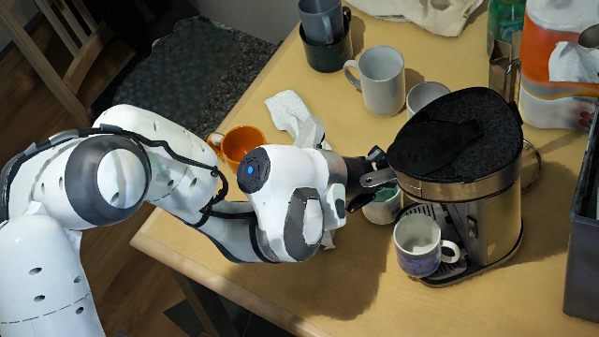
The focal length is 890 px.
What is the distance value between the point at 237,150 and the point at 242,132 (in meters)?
0.04

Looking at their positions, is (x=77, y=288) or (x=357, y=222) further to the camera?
(x=357, y=222)

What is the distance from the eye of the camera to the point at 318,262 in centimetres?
160.3

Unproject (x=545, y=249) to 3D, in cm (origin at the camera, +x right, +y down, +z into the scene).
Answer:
(43.0, 14.2, 155.0)

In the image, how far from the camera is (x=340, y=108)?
1.78 meters

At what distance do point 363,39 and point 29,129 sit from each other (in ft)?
4.77

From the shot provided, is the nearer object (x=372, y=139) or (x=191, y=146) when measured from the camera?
(x=191, y=146)

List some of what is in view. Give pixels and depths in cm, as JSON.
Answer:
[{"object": "tall white mug", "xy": [387, 76], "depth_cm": 176.4}, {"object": "cup", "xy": [424, 238], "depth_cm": 155.5}, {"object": "coffee maker", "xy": [457, 167], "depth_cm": 129.9}]

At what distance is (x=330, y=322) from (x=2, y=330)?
2.189ft

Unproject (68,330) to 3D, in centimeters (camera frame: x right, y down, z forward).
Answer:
(-25.9, 18.3, 99.6)

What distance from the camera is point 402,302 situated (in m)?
1.54

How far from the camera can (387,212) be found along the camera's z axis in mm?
1585

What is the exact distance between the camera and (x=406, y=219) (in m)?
1.50

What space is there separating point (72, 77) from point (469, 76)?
1021mm

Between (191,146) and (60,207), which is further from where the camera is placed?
(191,146)

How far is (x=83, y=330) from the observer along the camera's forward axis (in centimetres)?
101.0

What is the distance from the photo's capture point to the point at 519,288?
1517 millimetres

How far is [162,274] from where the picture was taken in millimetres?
2530
